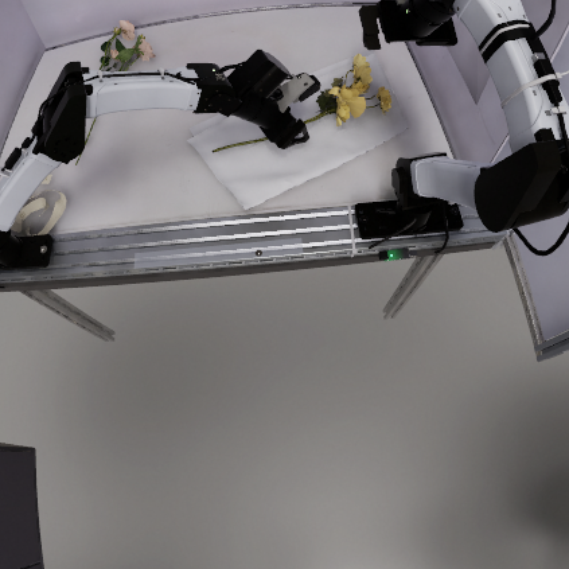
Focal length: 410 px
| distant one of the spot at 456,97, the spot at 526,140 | The spot at 456,97. |
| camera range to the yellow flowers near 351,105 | 30.7 in. |
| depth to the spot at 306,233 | 29.0 in. |
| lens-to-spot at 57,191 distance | 30.3 in. |
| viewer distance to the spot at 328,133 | 32.1 in. |
